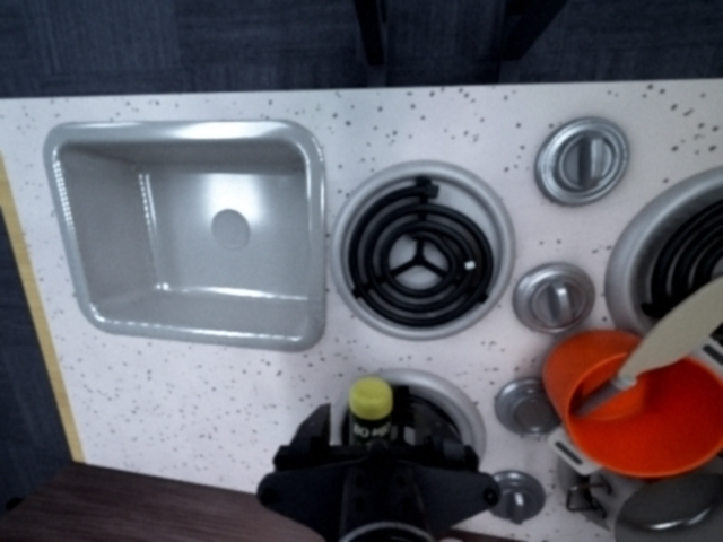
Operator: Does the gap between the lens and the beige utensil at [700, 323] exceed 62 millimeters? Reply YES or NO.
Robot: YES.
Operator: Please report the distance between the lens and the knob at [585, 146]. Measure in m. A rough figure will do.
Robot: About 0.17 meters.
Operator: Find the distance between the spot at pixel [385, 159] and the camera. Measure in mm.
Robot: About 197 millimeters.
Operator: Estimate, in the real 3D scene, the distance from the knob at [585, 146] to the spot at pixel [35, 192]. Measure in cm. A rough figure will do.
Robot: About 44 centimeters.
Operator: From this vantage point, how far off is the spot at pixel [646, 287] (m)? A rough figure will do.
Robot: About 0.19 meters.
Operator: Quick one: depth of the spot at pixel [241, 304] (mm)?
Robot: About 298 millimeters.
